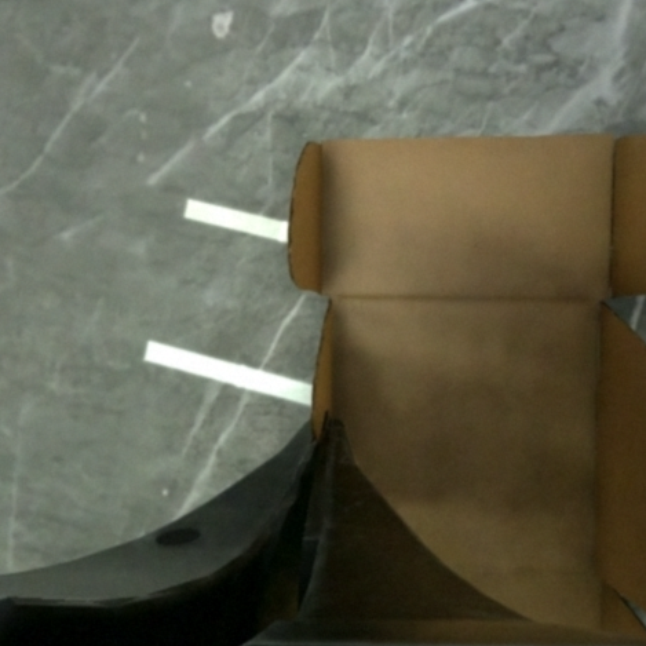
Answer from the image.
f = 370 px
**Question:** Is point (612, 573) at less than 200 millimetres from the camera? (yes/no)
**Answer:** yes

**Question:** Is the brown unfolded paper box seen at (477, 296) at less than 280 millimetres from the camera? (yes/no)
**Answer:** yes

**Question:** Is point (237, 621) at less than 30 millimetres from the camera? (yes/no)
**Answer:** no

